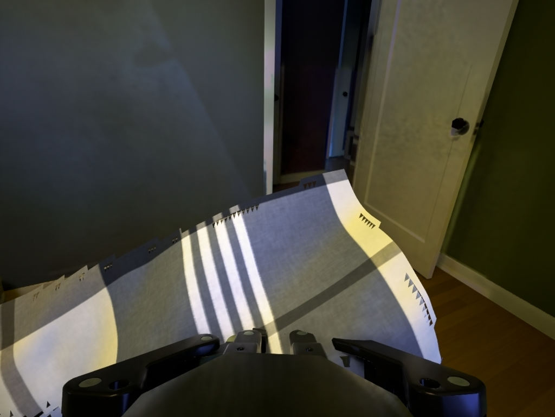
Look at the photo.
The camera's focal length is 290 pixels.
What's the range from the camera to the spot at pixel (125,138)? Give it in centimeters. 141.2 centimeters.
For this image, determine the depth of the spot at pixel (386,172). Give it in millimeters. 1936 millimeters.
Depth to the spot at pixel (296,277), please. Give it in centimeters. 16.5 centimeters.
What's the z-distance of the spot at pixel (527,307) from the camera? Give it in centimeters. 143.1 centimeters.
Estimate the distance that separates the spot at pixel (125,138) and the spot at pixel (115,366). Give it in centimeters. 153.8 centimeters.
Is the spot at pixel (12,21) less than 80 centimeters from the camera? No.
